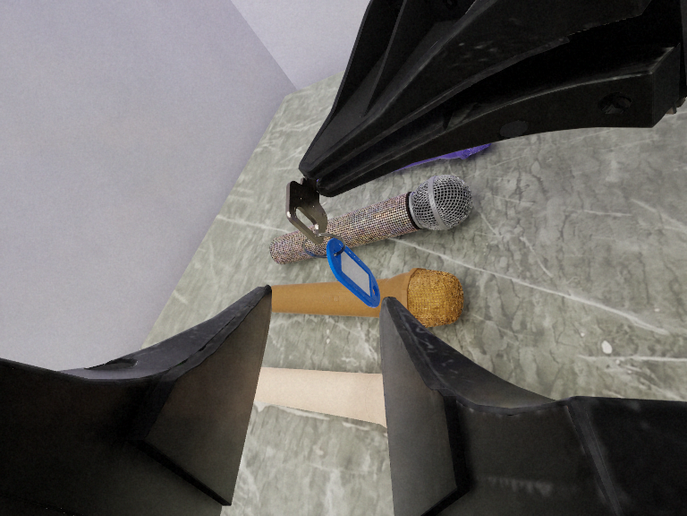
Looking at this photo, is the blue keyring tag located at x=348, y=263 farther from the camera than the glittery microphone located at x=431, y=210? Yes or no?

No.

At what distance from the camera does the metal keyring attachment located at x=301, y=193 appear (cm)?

Depth: 16.0 cm.

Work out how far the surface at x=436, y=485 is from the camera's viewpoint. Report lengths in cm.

6.9 cm from the camera.

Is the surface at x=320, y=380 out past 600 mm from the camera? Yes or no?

No.

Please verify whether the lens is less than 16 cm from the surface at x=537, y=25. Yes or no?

Yes.

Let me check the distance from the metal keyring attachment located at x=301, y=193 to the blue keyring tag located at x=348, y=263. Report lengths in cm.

I get 4.1 cm.

